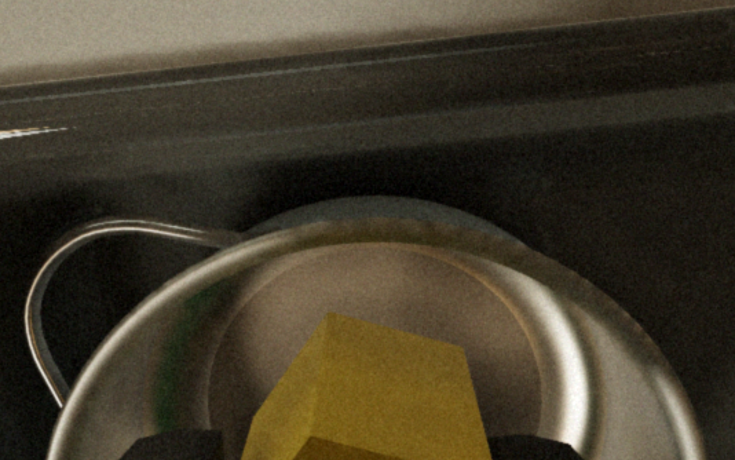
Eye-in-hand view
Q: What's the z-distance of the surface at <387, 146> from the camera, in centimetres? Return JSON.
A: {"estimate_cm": 15.6}
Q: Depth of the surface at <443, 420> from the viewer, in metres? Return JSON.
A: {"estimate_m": 0.107}
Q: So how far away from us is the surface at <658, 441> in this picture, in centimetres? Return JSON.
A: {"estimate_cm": 14.6}
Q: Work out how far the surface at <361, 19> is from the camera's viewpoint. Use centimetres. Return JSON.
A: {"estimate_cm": 11.0}
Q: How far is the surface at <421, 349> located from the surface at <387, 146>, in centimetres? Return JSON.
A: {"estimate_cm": 4.6}
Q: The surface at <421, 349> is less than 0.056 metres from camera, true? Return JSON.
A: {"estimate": false}
